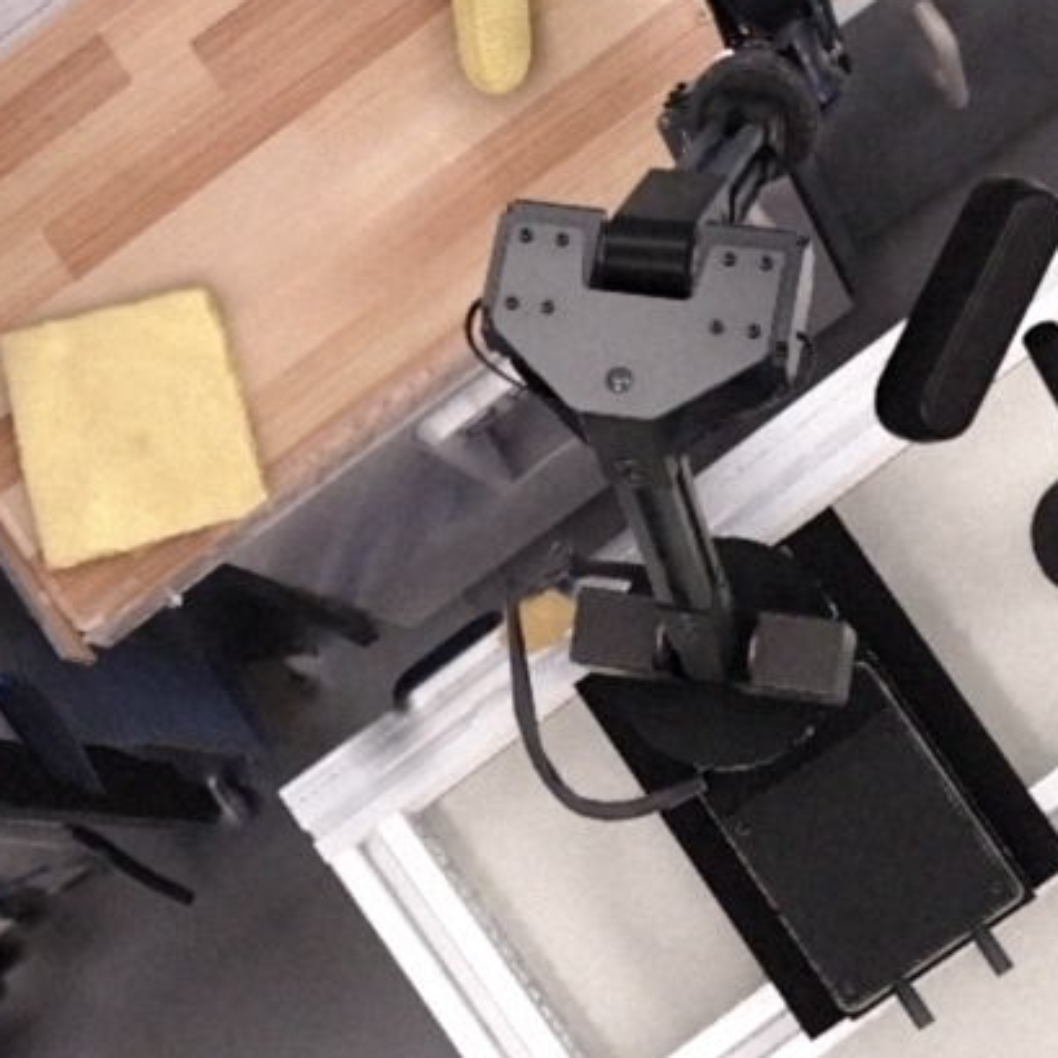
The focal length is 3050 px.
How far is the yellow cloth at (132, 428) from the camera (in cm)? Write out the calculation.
Physical size ≈ 11.1 cm
Edges: (101, 308), (161, 540)
Apparent size = √((161 - 101)² + (540 - 308)²) = 240 px
Distance from the camera = focal length × physical size / apparent size = 3050 × 11.1 / 240 = 141.1 cm
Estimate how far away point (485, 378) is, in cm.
149.6
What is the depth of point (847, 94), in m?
1.582
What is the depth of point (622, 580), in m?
1.304
